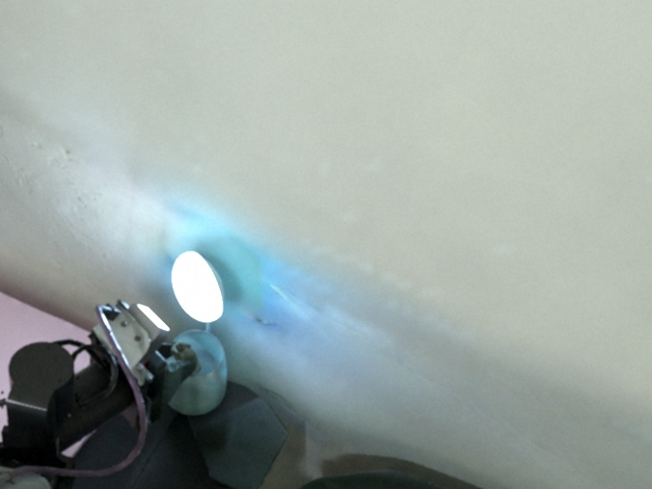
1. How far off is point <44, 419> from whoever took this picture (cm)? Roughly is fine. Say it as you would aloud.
ninety-seven centimetres
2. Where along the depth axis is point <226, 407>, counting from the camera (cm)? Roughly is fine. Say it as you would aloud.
one hundred thirty centimetres
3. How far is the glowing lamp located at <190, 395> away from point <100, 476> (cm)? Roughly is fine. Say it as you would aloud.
thirteen centimetres
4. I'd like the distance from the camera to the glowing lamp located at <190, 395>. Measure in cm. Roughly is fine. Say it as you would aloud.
one hundred twenty-five centimetres
